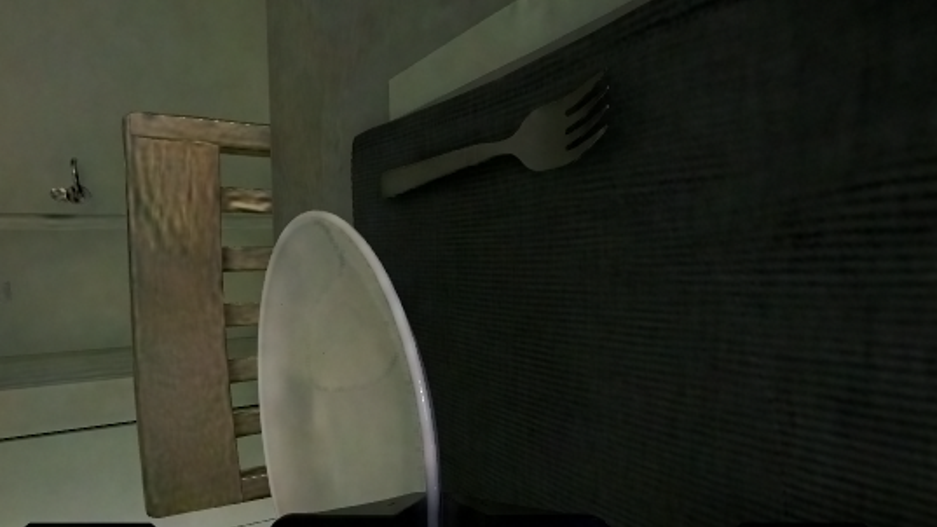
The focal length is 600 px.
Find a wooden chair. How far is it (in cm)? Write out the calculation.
Pixel: (182, 435)
Opposite edges: (195, 117), (206, 509)
Size in the image = √((206 - 195)² + (509 - 117)²) = 392 px
Real size ≈ 41.6 cm
Distance = focal length × real size / size in the image = 600 × 41.6 / 392 = 63.7 cm
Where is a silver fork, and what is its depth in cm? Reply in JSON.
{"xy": [548, 135], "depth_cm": 23.4}
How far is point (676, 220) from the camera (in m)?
0.187
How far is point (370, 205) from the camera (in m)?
0.381
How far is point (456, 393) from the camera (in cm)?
30.9
